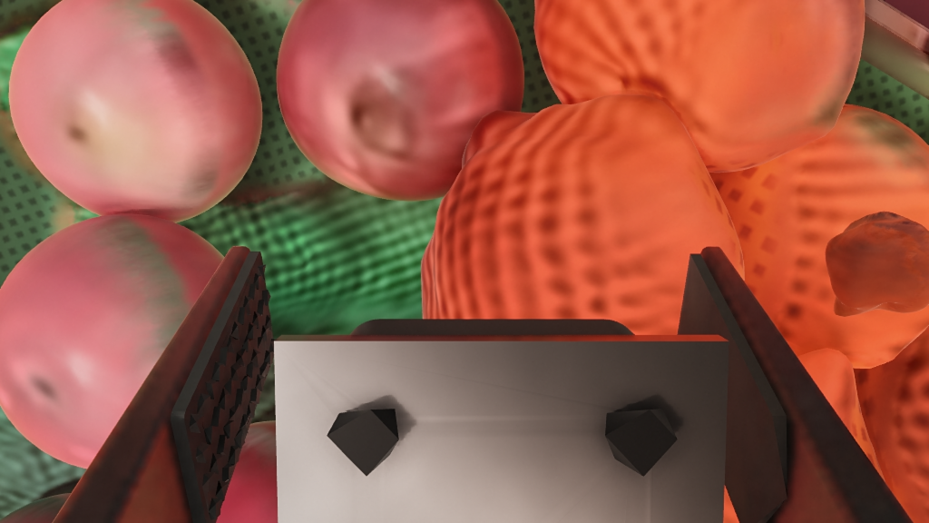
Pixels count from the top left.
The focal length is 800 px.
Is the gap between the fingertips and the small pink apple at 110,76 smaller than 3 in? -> No.
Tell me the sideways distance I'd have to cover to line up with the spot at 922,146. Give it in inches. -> My estimate is 5.7 in to the right.
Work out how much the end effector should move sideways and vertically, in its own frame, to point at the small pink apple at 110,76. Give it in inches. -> The gripper should go 4.2 in to the left and 0.7 in up.
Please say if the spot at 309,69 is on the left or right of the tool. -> My answer: left.
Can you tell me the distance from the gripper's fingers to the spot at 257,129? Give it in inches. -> Approximately 5.7 in.
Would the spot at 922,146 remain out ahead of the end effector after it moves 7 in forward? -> No.
